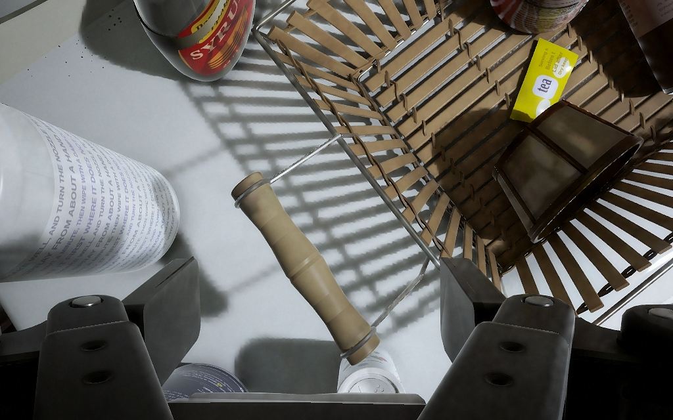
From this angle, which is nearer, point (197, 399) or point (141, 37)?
point (197, 399)

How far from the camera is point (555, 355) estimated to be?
0.061 m

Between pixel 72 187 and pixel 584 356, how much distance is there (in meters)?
0.227

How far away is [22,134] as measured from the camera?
21.2 cm

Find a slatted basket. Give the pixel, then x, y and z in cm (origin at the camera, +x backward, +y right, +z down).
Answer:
(326, 290), at (-25.9, -0.5, 4.0)

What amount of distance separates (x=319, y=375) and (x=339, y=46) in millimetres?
235

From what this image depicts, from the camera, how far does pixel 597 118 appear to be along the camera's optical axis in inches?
12.73

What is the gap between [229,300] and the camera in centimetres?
39.3

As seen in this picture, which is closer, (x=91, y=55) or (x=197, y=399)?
(x=197, y=399)

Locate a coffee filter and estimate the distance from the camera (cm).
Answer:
(545, 153), 31.7 cm

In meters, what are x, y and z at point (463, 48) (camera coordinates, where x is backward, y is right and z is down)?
(-0.396, 0.096, -0.122)

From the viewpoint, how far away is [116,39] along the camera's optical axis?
41.2 centimetres

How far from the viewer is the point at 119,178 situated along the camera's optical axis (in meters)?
0.294

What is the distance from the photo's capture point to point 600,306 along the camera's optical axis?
28.9cm

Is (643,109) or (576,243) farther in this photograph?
(643,109)

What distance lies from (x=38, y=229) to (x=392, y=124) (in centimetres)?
25.4

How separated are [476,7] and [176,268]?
35.3 centimetres

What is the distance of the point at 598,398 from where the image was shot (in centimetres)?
8.3

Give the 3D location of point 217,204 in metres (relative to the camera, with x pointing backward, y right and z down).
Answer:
(-0.398, -0.090, -0.004)
